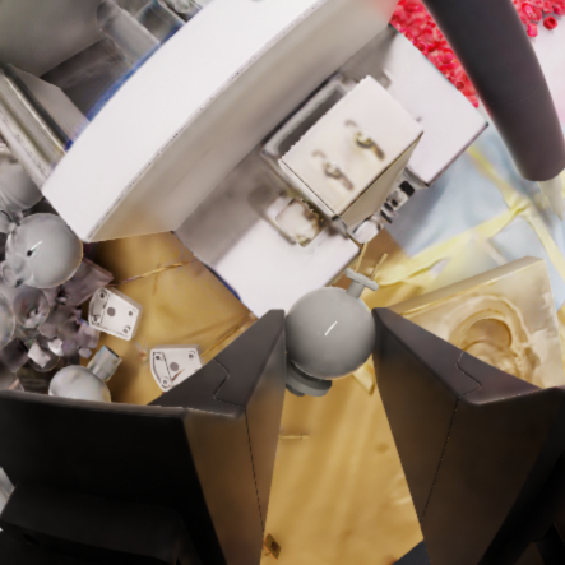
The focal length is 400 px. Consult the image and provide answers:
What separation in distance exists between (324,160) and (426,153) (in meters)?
0.048

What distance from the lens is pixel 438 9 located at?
0.373 feet

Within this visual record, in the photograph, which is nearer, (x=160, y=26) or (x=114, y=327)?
(x=160, y=26)

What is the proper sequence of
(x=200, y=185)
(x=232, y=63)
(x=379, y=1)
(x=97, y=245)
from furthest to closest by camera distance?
(x=97, y=245) > (x=200, y=185) > (x=379, y=1) > (x=232, y=63)

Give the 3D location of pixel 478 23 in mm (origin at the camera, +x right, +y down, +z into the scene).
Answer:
(68, -91, 110)

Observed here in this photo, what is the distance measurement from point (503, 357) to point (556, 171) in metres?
0.111

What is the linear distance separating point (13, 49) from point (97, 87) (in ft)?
0.122

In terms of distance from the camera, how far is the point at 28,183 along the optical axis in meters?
0.151

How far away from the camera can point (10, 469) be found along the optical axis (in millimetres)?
41

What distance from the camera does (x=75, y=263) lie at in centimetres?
17.9

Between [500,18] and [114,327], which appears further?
[114,327]

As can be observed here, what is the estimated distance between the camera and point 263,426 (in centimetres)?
7.2

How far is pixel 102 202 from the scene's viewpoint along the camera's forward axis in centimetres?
8.5

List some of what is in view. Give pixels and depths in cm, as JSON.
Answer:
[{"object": "small grey ball", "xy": [311, 325], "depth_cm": 9.4}, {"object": "white plastic plate", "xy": [116, 306], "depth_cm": 23.1}, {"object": "white machine", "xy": [200, 44], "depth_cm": 7.8}]

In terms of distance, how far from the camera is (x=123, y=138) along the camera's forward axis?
8.2 centimetres

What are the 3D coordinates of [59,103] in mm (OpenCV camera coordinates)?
(-74, -57, 110)

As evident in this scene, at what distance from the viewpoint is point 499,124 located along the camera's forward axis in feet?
0.495

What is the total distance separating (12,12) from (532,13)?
28.1 cm
